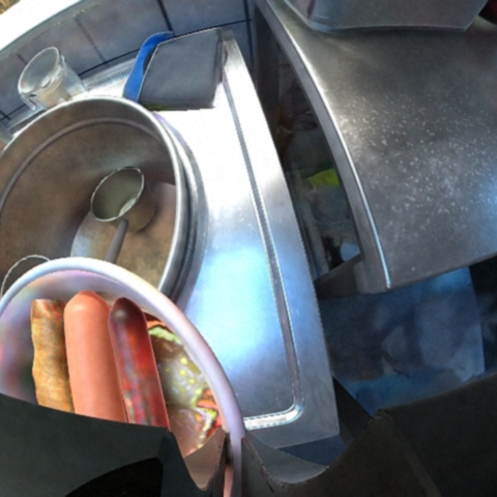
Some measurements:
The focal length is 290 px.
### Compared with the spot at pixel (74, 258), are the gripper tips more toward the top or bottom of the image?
bottom

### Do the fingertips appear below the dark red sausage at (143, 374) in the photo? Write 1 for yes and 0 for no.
1

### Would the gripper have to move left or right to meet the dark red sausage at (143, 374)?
left

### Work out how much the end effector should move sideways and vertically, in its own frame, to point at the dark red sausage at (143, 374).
left 1.5 inches, up 0.7 inches

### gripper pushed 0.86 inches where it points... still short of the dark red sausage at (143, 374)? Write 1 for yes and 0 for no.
0

